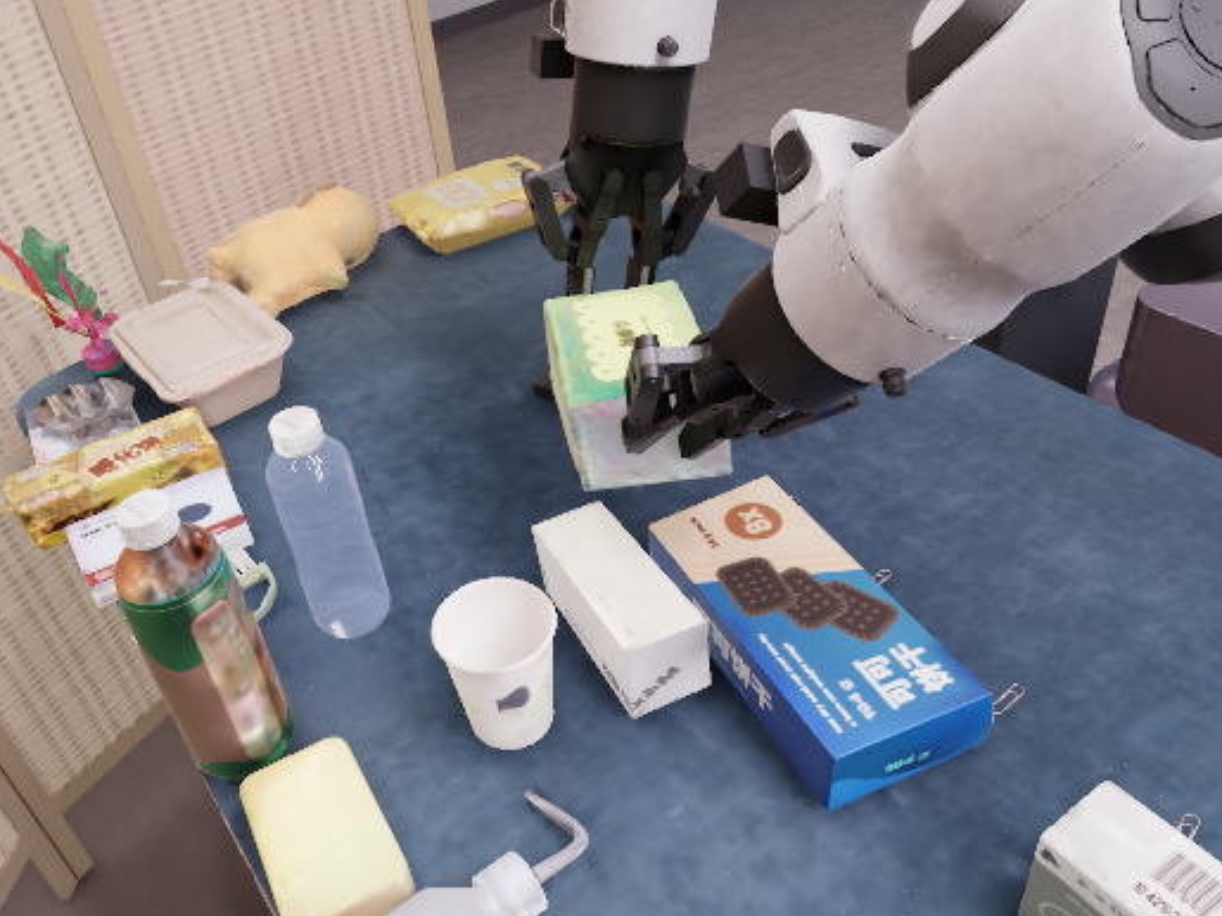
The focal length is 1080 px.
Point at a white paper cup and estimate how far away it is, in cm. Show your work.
Pixel: (511, 625)
Edge pixels: (493, 579), (493, 746)
Span in the image = 746 - 579 = 167 px
Actual span ≈ 10.2 cm
Depth = focal length · actual span / span in the image = 1080 · 10.2 / 167 = 66.0 cm
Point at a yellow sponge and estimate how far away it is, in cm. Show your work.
Pixel: (321, 784)
Edge pixels: (267, 875), (383, 817)
Span in the image = √((383 - 267)² + (875 - 817)²) = 130 px
Actual span ≈ 6.9 cm
Depth = focal length · actual span / span in the image = 1080 · 6.9 / 130 = 57.3 cm
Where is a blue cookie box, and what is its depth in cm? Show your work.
Pixel: (819, 644)
Edge pixels: (718, 496), (920, 768)
Span in the image = √((920 - 718)² + (768 - 496)²) = 339 px
Actual span ≈ 21.2 cm
Depth = focal length · actual span / span in the image = 1080 · 21.2 / 339 = 67.5 cm
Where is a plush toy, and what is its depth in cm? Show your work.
Pixel: (314, 257)
Edge pixels: (263, 216), (308, 297)
Span in the image = √((308 - 263)² + (297 - 216)²) = 93 px
Actual span ≈ 9.5 cm
Depth = focal length · actual span / span in the image = 1080 · 9.5 / 93 = 110.3 cm
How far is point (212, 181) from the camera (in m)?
1.406
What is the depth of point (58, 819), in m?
1.529
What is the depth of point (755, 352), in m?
0.500
